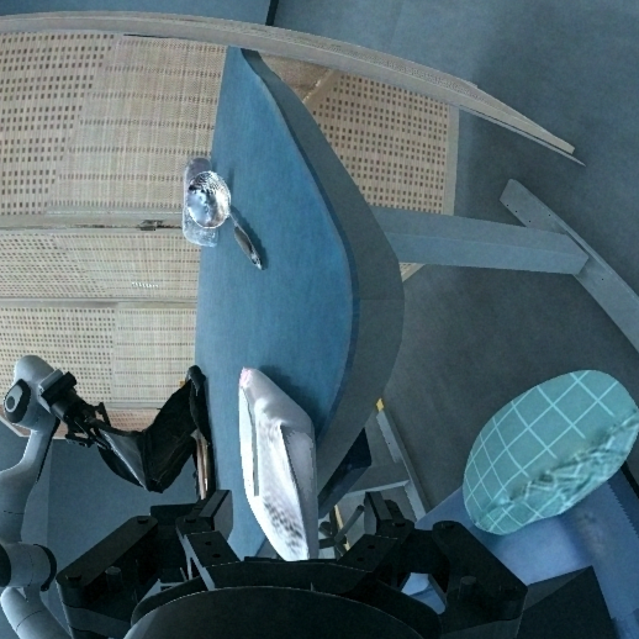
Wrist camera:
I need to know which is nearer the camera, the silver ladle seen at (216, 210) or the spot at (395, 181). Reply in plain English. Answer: Of the silver ladle seen at (216, 210) and the spot at (395, 181), the one in front from the camera's view is the silver ladle seen at (216, 210).
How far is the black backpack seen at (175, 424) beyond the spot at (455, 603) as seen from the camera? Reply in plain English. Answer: The depth offset of the black backpack seen at (175, 424) relative to the spot at (455, 603) is 29.1 inches.
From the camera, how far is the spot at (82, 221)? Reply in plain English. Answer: The spot at (82, 221) sits 31.9 inches from the camera.
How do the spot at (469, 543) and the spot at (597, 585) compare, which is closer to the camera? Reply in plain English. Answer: Of the spot at (469, 543) and the spot at (597, 585), the lower depth value goes to the spot at (469, 543).
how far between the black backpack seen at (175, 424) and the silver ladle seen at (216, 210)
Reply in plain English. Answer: From the black backpack seen at (175, 424) to the silver ladle seen at (216, 210) it is 20.8 inches.
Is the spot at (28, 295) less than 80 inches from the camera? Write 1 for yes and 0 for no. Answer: 1
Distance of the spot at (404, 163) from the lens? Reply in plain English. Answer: The spot at (404, 163) sits 40.9 inches from the camera.
